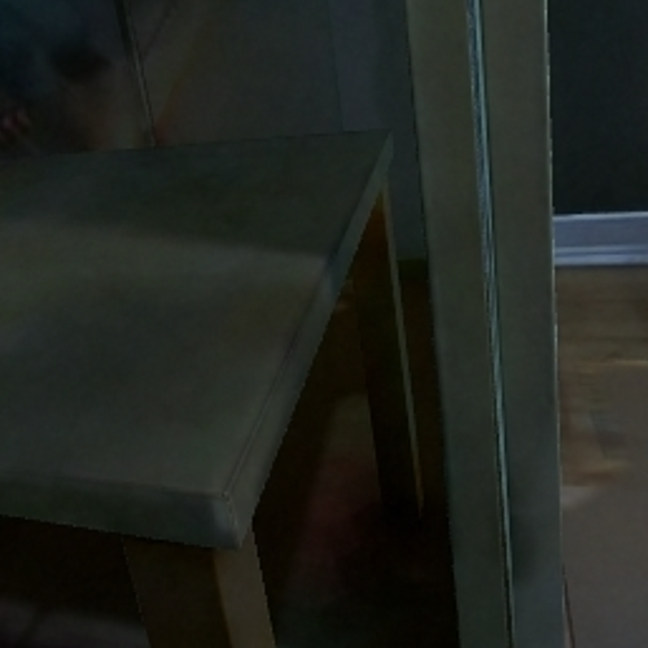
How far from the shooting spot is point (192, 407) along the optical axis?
1.199 feet

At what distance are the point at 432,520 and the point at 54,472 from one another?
0.731m

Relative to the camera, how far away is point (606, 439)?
1.101 m

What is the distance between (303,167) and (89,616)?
0.601 m

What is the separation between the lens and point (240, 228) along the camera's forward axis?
0.569 metres

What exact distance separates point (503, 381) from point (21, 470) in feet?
1.040

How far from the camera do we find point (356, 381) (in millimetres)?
1269

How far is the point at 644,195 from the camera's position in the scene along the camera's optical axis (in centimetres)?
148.6

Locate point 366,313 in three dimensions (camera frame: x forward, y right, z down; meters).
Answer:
(0.852, 0.043, -0.019)

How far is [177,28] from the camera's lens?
1.381 metres

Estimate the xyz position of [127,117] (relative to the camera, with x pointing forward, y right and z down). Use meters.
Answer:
(1.379, -0.408, -0.427)

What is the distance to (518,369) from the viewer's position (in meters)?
0.512

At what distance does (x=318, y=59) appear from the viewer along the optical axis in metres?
1.370

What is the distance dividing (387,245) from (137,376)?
1.502ft

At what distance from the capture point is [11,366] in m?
0.416

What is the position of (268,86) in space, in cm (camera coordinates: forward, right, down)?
(141.6, -11.7, -49.4)
